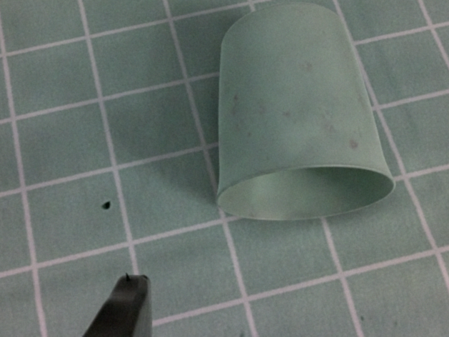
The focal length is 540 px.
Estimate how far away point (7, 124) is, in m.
0.285
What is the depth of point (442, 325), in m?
0.249
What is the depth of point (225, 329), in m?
0.250
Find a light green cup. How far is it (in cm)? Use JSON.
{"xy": [270, 153], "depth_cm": 20.7}
